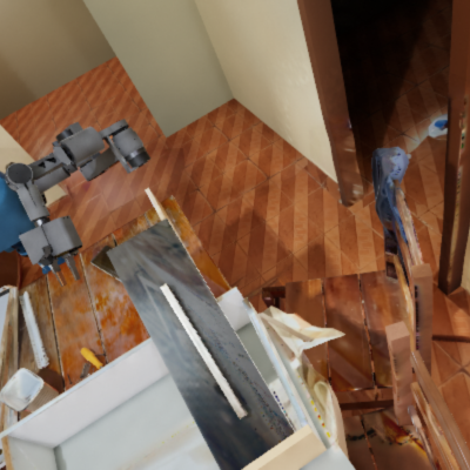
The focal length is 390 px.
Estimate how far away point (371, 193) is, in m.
2.250
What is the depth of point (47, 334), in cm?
120.5
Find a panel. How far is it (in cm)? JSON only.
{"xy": [14, 342], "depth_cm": 120.5}
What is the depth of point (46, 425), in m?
0.893
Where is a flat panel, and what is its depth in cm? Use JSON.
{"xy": [203, 337], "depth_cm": 85.2}
